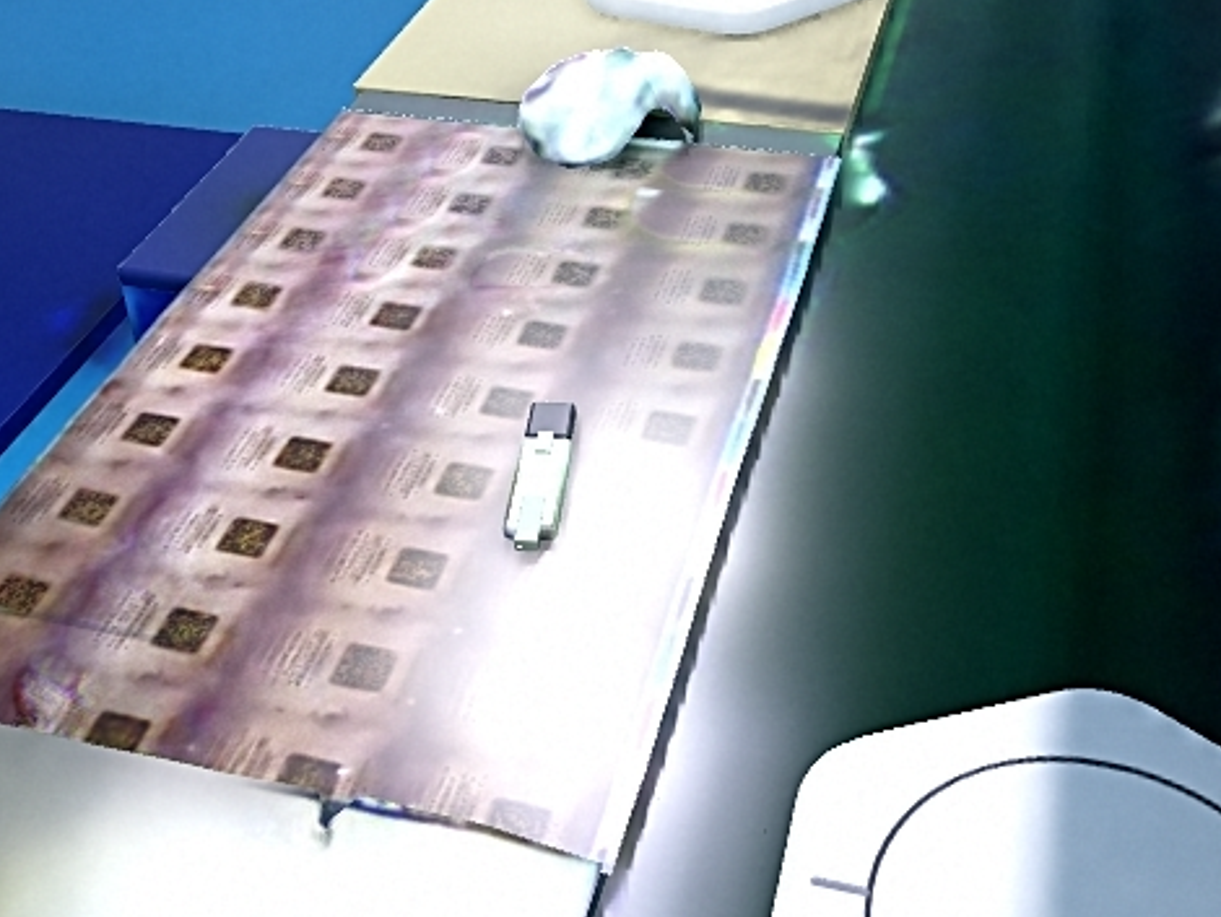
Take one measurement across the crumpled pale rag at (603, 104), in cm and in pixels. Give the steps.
Physical span ≈ 12.2 cm
Edges: (517, 125), (690, 85)
Span in pixels = √((690 − 517)² + (125 − 85)²) = 178 px
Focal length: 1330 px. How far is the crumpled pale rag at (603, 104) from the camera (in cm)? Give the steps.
Distance from the camera = focal length × physical span ÷ span in pixels = 1330 × 12.2 ÷ 178 = 91.2 cm
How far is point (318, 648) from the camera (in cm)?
62.0
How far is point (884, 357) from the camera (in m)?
0.779
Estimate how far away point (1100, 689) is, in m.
0.601
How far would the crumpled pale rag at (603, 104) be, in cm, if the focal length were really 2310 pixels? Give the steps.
Distance from the camera = focal length × physical span ÷ span in pixels = 2310 × 12.2 ÷ 178 = 158.3 cm
